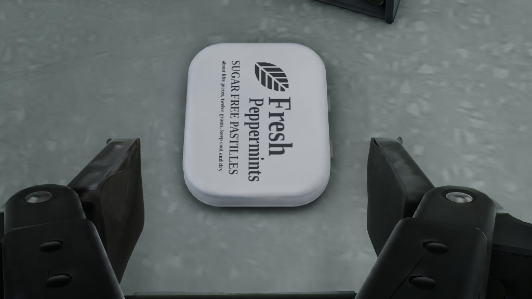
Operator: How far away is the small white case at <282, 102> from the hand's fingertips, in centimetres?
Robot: 6.1 centimetres
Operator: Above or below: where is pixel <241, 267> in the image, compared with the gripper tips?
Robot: below
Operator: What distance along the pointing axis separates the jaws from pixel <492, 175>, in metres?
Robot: 0.057 metres
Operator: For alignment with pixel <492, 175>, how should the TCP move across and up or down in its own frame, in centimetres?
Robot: right by 8.2 centimetres and down by 2.0 centimetres
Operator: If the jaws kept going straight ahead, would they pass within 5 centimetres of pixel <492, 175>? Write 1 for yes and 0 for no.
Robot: 0
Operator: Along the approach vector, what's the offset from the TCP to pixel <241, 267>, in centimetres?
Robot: 3.6 centimetres
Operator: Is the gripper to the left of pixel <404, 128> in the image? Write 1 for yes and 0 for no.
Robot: 1
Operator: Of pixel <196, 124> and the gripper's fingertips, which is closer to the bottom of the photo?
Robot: the gripper's fingertips
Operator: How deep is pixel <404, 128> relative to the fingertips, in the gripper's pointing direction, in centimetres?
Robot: 7.0 centimetres
